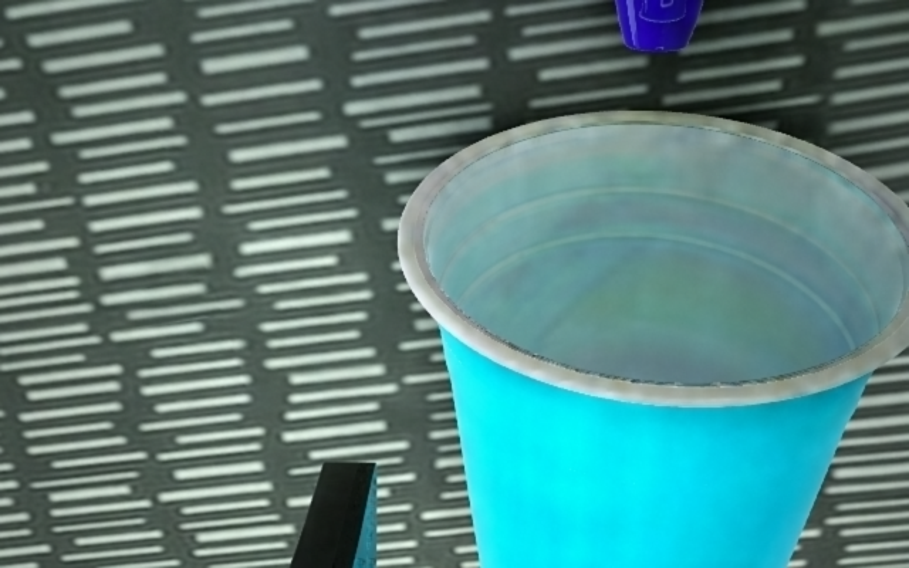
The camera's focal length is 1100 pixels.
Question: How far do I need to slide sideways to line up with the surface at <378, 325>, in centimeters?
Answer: 5 centimeters left, more or less.

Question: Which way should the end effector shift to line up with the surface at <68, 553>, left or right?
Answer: Should be left.

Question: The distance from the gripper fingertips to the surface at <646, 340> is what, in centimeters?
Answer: That's about 10 centimeters.

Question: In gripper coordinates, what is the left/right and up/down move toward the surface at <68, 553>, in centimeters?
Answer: It's 14 centimeters left and 8 centimeters down.

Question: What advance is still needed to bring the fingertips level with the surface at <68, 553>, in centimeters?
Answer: 12 centimeters forward.

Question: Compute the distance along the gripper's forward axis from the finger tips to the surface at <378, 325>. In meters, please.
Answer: The surface at <378, 325>: 0.10 meters.

